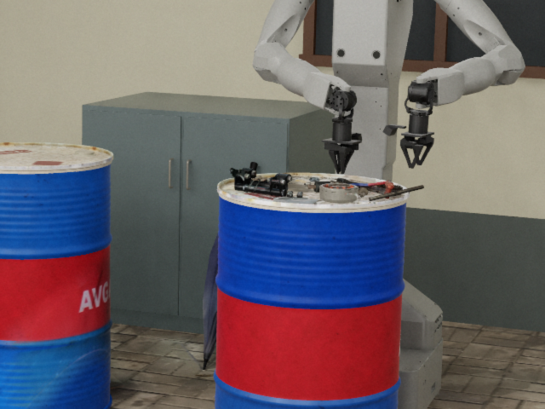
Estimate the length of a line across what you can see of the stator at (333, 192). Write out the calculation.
Actual size ≈ 11.3 cm
Edges: (319, 192), (357, 192)
Size in pixels = 357 − 319 = 38 px
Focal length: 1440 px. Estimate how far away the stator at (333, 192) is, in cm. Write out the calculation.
Depth = focal length × actual size / size in pixels = 1440 × 11.3 / 38 = 428.2 cm
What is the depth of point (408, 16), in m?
4.971
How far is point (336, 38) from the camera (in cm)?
474.3
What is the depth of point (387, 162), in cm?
483.6
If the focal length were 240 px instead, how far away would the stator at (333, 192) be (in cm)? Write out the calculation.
Depth = focal length × actual size / size in pixels = 240 × 11.3 / 38 = 71.4 cm
